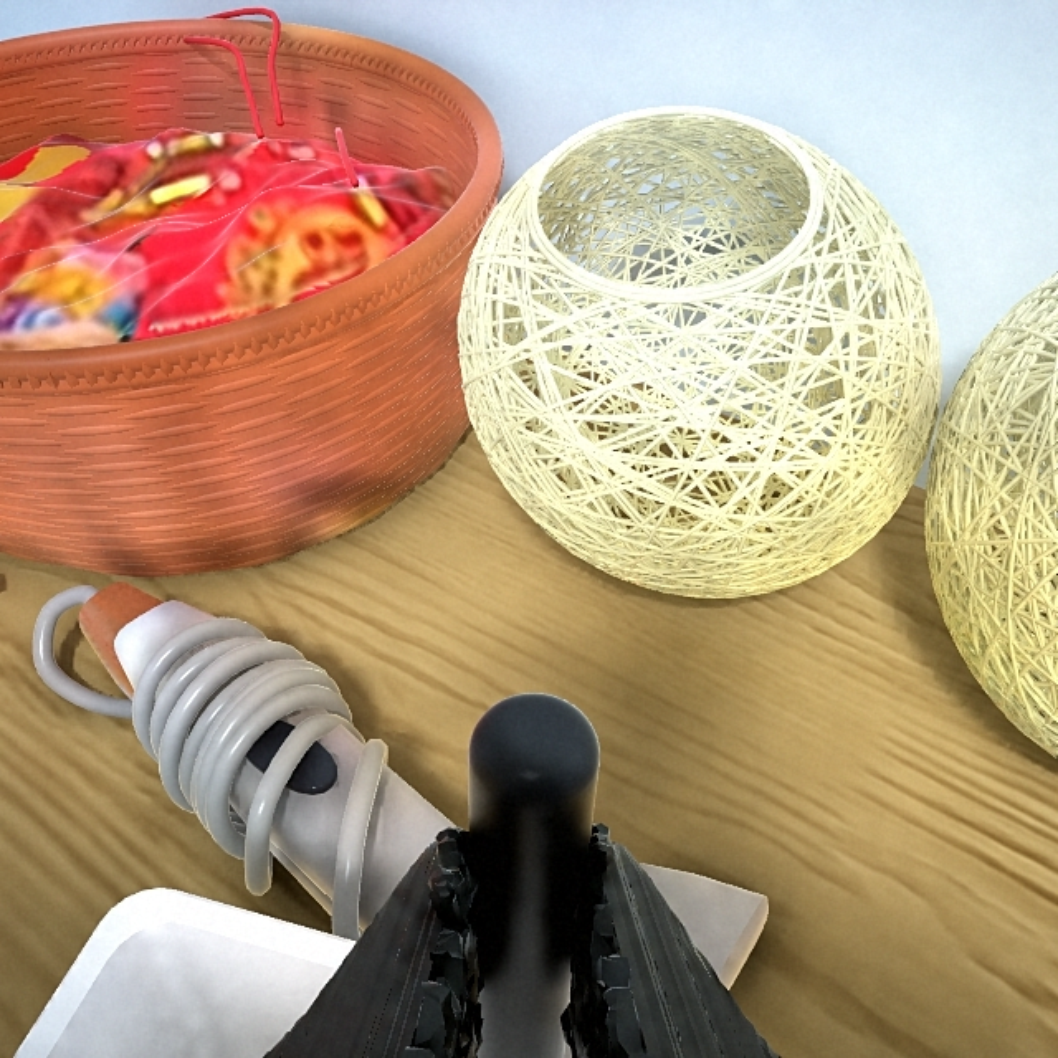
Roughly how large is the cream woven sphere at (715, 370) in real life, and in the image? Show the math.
Actual size: about 12.7 cm
Endpoints: (522, 176), (877, 532)
Apparent size = sqrt((877 - 522)^2 + (532 - 176)^2) = 503 px
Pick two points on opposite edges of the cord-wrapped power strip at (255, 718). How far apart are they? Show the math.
Actual size: about 4.6 cm
Endpoints: (172, 800), (313, 662)
Apparent size = sqrt((313 - 172)^2 + (800 - 662)^2) = 197 px
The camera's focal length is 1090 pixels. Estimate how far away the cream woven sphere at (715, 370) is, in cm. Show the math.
Distance = focal length * actual size / apparent size = 1090 * 12.7 / 503 = 27.5 cm
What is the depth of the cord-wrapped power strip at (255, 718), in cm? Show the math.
Distance = focal length * actual size / apparent size = 1090 * 4.6 / 197 = 25.5 cm
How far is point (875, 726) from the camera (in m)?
0.29
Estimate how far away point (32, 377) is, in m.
0.27
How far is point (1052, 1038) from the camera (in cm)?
23.0
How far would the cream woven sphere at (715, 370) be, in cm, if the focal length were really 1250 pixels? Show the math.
Distance = focal length * actual size / apparent size = 1250 * 12.7 / 503 = 31.6 cm
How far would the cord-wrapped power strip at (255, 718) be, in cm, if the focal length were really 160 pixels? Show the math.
Distance = focal length * actual size / apparent size = 160 * 4.6 / 197 = 3.7 cm
